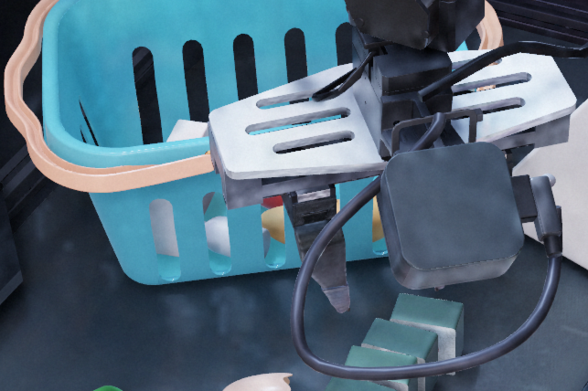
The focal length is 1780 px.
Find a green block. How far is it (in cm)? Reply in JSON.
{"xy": [414, 340], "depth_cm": 96.9}
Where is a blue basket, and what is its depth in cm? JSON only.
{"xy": [105, 22], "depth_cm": 110.0}
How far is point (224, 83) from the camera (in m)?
1.13
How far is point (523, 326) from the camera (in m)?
0.65
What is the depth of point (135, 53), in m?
1.23
